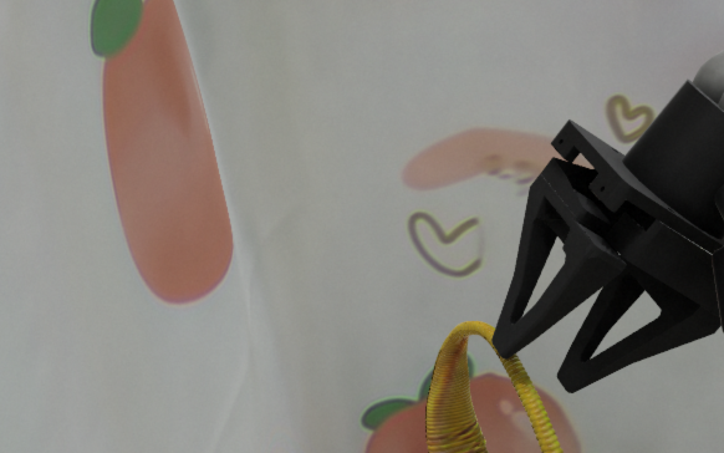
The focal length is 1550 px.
### Tell which is farther away: the point at (x=433, y=378) or the point at (x=696, y=336).
the point at (x=433, y=378)

### How far from the point at (x=621, y=208) is the point at (x=689, y=320)? Use meters.
roughly 0.06 m

### The point at (x=705, y=174) to the point at (x=696, y=336), how far? Use meters.
roughly 0.08 m

